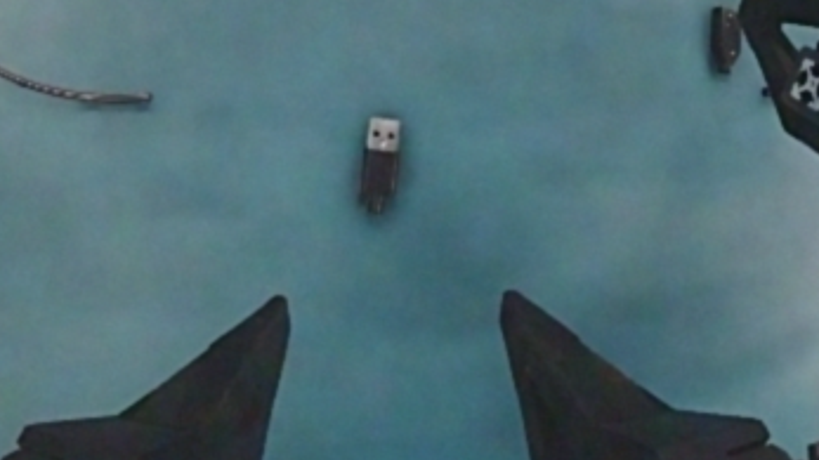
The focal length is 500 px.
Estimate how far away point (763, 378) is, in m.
0.25
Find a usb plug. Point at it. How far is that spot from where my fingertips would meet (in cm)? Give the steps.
Where the fingertips would meet: at (393, 324), depth ~ 13.4 cm
Usb plug: at (388, 166), depth ~ 19.4 cm
Forward = object depth - fingertip depth = 19.4 - 13.4 = 6.0 cm
Right of the fingertips ~ -0.1 cm
Down from the fingertips ~ -4.5 cm
Total distance = sqrt(forward**2 + right**2 + down**2) = sqrt(6.0**2 + (-0.1)**2 + (-4.5)**2) = 7.5 cm
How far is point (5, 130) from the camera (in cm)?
17.5
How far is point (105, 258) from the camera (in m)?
0.19
